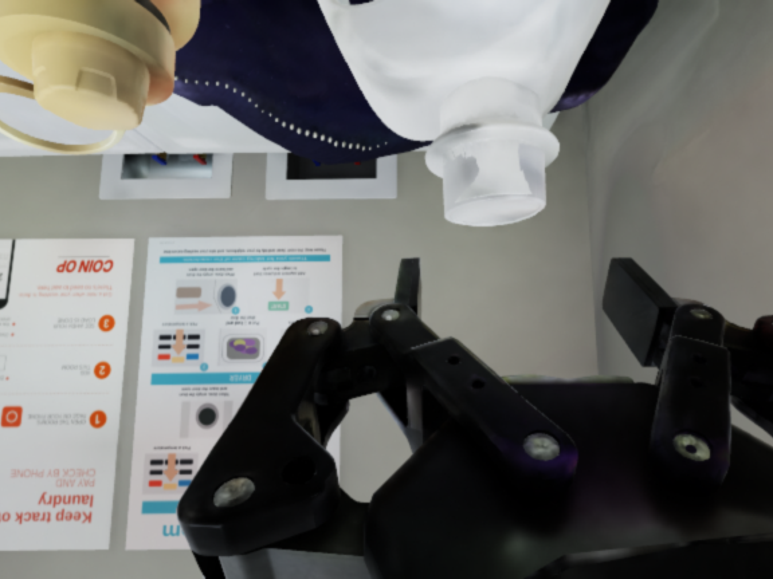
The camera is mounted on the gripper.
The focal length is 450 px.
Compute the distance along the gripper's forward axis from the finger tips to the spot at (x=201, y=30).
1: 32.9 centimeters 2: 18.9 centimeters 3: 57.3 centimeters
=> 1: 32.9 centimeters
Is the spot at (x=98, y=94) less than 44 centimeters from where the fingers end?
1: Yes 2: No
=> 1: Yes
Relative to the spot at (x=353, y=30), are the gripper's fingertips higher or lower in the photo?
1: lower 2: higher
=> 1: lower
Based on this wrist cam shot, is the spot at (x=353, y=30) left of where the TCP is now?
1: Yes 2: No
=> 1: Yes
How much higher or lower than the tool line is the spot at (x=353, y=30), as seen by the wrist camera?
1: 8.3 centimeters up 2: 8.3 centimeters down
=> 1: 8.3 centimeters up
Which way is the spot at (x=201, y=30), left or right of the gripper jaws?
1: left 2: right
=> 1: left
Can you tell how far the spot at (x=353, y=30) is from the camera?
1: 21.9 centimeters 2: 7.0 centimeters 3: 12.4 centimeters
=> 1: 21.9 centimeters
